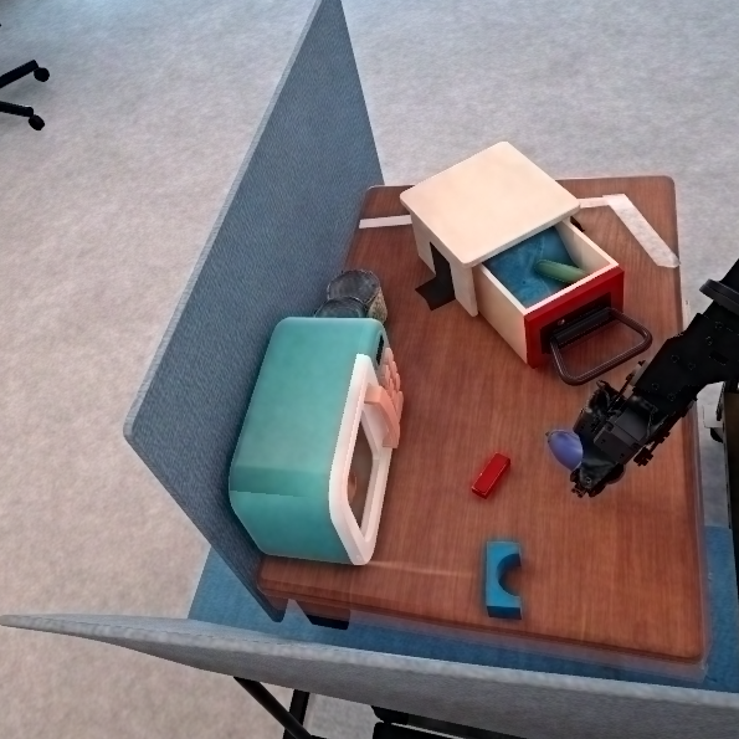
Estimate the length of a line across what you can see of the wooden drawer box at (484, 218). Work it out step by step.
True span ≈ 17.7 cm
Opposite edges: (426, 264), (543, 172)
Span in the image = sqrt((543 - 426)^2 + (264 - 172)^2) = 149 px
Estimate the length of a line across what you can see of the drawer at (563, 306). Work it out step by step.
True span ≈ 13.9 cm
Opposite edges: (504, 337), (623, 276)
Span in the image = sqrt((623 - 504)^2 + (337 - 276)^2) = 134 px
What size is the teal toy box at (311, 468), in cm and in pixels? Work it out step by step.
True span ≈ 23.4 cm
Opposite edges: (291, 557), (345, 318)
Span in the image = sqrt((345 - 291)^2 + (557 - 318)^2) = 245 px
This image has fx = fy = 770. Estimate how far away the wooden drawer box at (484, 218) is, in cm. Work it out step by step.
Depth = focal length * true span / span in the image = 770 * 17.7 / 149 = 91.5 cm
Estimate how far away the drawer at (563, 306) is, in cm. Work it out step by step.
Depth = focal length * true span / span in the image = 770 * 13.9 / 134 = 79.9 cm
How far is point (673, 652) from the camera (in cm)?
63.7
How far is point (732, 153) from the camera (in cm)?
187.5
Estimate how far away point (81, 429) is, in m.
1.867
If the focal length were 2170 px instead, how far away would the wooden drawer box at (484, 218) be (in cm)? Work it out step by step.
Depth = focal length * true span / span in the image = 2170 * 17.7 / 149 = 257.8 cm
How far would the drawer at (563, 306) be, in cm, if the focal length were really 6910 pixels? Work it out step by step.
Depth = focal length * true span / span in the image = 6910 * 13.9 / 134 = 716.8 cm
